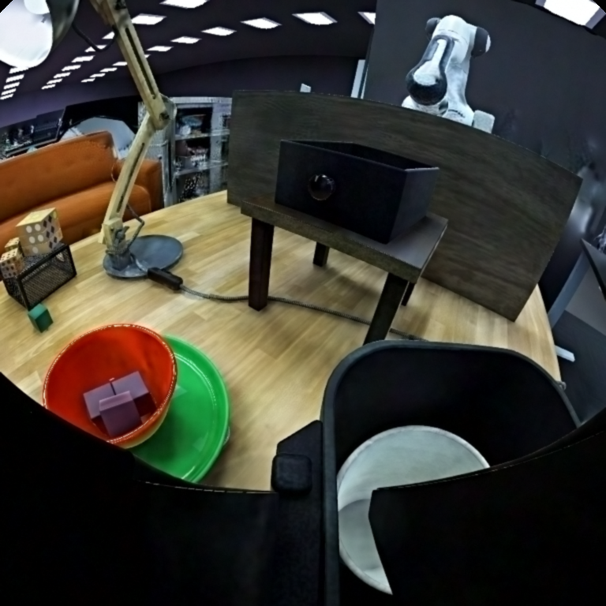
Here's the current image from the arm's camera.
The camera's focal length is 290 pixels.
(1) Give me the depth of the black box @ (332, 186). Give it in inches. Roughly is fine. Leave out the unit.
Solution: 9
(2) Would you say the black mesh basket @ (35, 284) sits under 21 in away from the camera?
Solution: yep
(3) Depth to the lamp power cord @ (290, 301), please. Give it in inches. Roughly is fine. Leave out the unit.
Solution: 16
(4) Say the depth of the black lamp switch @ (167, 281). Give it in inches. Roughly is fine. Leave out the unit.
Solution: 15
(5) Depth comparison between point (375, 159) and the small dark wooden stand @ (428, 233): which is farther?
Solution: point (375, 159)
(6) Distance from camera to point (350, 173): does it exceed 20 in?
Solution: nope
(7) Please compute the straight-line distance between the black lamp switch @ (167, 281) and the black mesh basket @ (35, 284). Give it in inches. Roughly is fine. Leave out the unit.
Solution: 9
